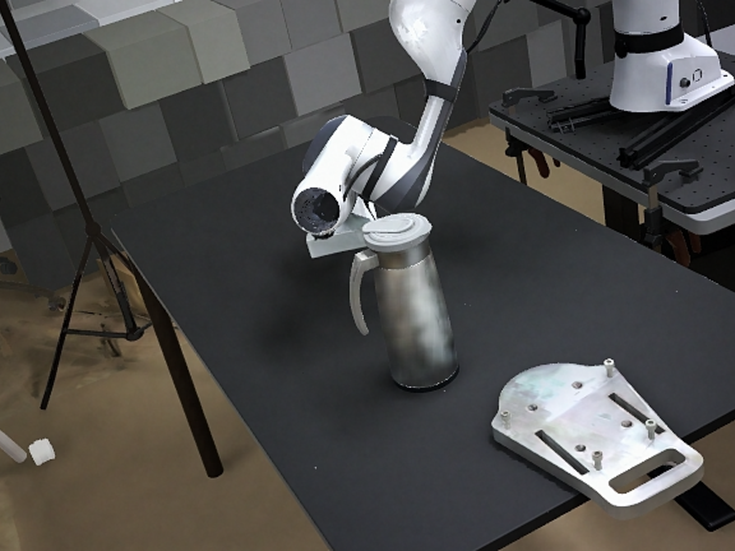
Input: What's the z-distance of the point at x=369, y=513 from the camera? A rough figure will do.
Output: ~1.2 m
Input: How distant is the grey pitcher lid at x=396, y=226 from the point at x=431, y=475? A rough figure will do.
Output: ~0.3 m
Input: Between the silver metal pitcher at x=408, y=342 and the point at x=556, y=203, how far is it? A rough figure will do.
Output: ~0.6 m
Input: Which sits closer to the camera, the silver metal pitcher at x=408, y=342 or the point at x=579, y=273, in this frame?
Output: the silver metal pitcher at x=408, y=342
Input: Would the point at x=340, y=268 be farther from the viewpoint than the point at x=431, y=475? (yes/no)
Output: yes
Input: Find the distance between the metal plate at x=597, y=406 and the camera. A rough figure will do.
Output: ~1.2 m
